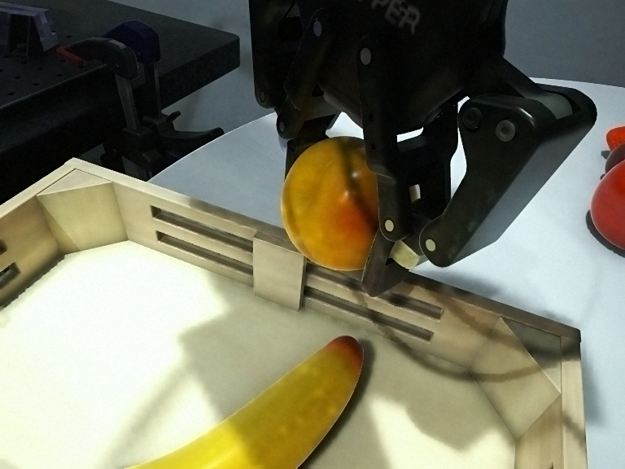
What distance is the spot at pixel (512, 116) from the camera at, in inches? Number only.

4.1

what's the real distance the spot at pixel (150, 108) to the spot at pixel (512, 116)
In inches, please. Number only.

17.4

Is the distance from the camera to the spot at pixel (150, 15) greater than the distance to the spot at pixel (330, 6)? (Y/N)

Y

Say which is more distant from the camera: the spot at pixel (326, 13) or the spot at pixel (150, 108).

spot at pixel (150, 108)

